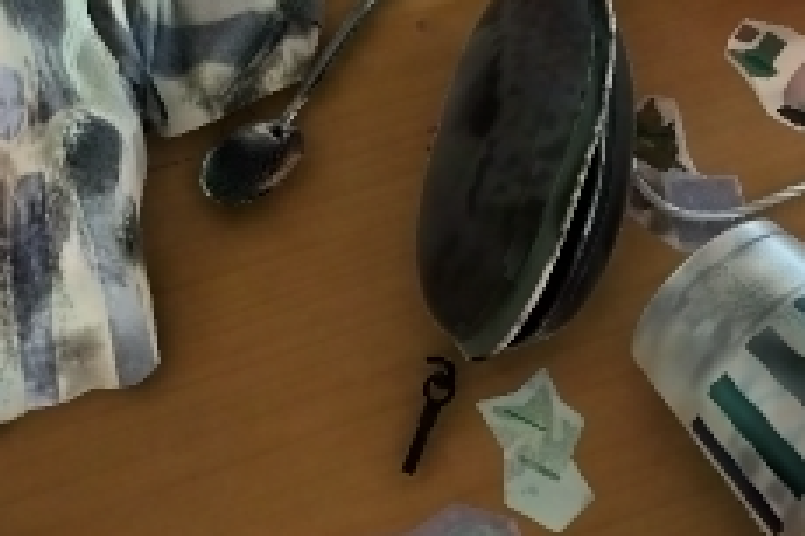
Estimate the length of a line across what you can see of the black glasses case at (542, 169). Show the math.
Real size ≈ 7.1 cm
Opposite edges: (431, 144), (629, 189)
Apparent size = √((629 − 431)² + (189 − 144)²) = 203 px
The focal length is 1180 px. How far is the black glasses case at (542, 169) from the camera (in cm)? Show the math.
Depth = focal length × real size / apparent size = 1180 × 7.1 / 203 = 41.3 cm
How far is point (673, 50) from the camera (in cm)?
49.4
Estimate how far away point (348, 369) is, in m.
0.43
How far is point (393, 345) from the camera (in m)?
0.43
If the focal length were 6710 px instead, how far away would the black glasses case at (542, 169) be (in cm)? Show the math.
Depth = focal length × real size / apparent size = 6710 × 7.1 / 203 = 234.7 cm
